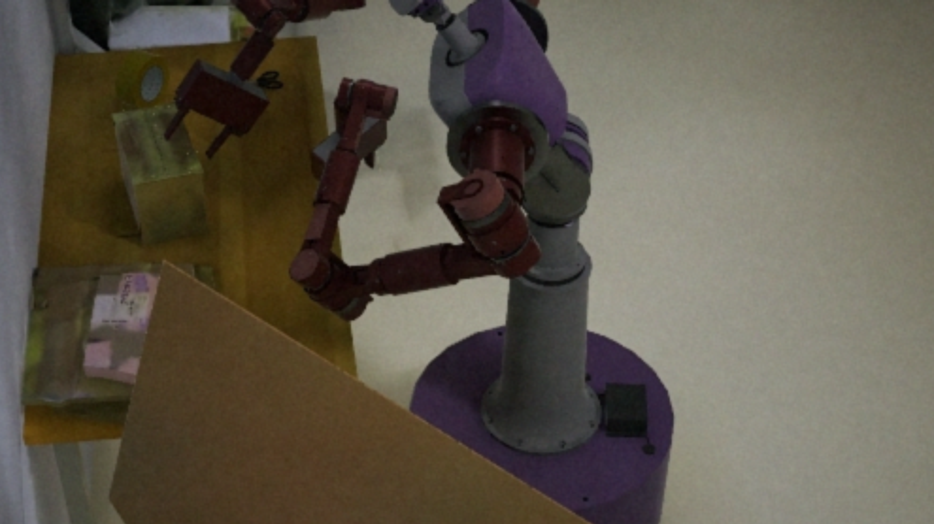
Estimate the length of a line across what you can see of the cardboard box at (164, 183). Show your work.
True span: about 28.1 cm
Edges: (149, 107), (176, 239)
Apparent span = sqrt((176 - 149)^2 + (239 - 107)^2) = 135 px
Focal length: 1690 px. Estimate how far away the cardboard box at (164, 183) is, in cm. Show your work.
Depth = focal length * true span / apparent span = 1690 * 28.1 / 135 = 351.8 cm
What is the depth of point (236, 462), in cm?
292.1
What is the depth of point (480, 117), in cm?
285.8
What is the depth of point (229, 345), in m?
2.796
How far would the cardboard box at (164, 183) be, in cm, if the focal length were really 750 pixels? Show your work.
Depth = focal length * true span / apparent span = 750 * 28.1 / 135 = 156.1 cm
